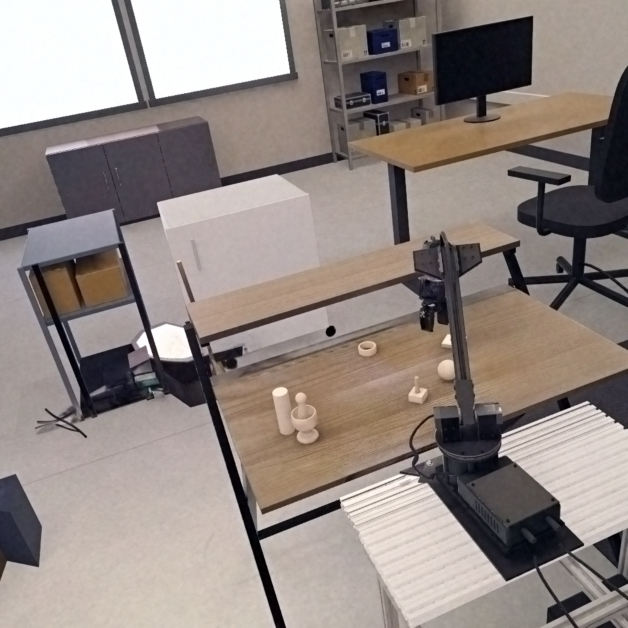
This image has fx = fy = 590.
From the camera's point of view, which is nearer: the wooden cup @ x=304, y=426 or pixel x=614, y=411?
the wooden cup @ x=304, y=426
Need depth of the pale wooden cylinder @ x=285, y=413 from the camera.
about 109.5 cm
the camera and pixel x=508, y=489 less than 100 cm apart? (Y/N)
Y
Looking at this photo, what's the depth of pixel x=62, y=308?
about 235.1 cm
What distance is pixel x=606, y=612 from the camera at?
about 73.4 cm
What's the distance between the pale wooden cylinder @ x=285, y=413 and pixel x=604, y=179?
about 178.0 cm
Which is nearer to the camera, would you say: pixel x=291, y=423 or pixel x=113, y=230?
pixel x=291, y=423
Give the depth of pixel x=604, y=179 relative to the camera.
about 225.0 cm
